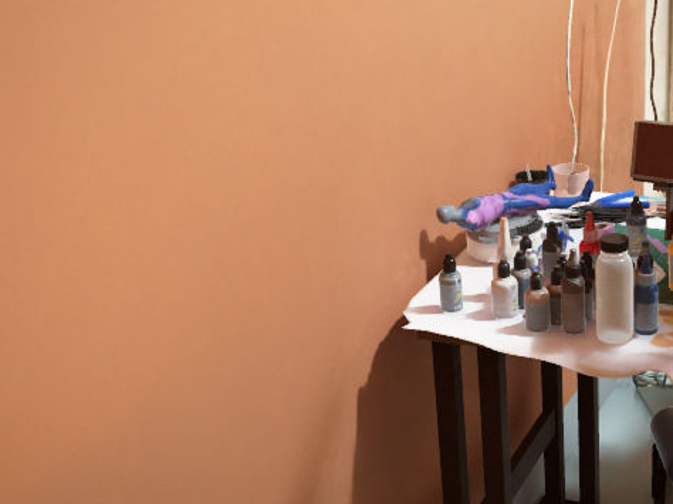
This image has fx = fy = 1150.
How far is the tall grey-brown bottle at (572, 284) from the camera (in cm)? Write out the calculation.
Physical span ~ 12.6 cm
Endpoints: (572, 248), (572, 335)
Span in the image = 335 - 248 = 87 px
Distance from the camera = focal length * physical span / span in the image = 1150 * 12.6 / 87 = 166.6 cm
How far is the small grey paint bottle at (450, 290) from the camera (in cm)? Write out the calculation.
Physical span ~ 6.1 cm
Endpoints: (450, 272), (450, 312)
Span in the image = 312 - 272 = 40 px
Distance from the camera = focal length * physical span / span in the image = 1150 * 6.1 / 40 = 175.4 cm
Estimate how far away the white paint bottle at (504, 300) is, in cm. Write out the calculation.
Physical span ~ 6.1 cm
Endpoints: (504, 278), (504, 319)
Span in the image = 319 - 278 = 41 px
Distance from the camera = focal length * physical span / span in the image = 1150 * 6.1 / 41 = 171.1 cm
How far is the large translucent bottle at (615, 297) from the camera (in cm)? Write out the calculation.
Physical span ~ 4.9 cm
Endpoints: (596, 297), (632, 297)
Span in the image = 632 - 596 = 36 px
Distance from the camera = focal length * physical span / span in the image = 1150 * 4.9 / 36 = 156.5 cm
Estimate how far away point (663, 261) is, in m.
1.846
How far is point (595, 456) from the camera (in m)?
2.330
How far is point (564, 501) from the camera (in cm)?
242.4
